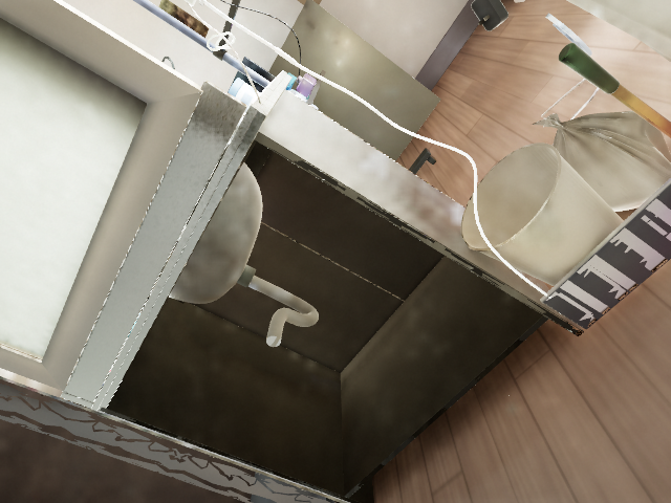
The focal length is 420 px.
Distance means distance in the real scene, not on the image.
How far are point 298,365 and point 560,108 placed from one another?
4.448ft

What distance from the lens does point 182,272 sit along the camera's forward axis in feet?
3.312

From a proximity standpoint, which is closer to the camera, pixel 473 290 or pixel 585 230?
pixel 585 230

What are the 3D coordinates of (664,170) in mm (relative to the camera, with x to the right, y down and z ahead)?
(665, -164, 841)

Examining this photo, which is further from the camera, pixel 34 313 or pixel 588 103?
pixel 588 103

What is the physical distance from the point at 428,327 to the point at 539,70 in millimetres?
1231

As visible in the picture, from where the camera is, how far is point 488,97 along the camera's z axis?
2.070 meters

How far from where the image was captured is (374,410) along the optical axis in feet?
4.473

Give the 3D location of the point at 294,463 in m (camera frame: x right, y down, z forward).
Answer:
(-0.126, 0.648, 1.269)

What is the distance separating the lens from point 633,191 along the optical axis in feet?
3.070

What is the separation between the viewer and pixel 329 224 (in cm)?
139.6

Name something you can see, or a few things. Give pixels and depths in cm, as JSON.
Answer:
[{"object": "long white cord", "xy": [373, 109], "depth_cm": 79.7}, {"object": "plunger", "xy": [571, 51], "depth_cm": 72.2}]

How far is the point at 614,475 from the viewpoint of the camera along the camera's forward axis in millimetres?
773

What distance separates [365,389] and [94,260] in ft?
3.251

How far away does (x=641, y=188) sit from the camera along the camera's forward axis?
0.915m

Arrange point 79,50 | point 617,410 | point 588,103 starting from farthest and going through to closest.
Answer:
point 588,103 > point 617,410 > point 79,50

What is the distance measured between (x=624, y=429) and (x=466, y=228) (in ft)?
1.699

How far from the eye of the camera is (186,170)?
77.1 cm
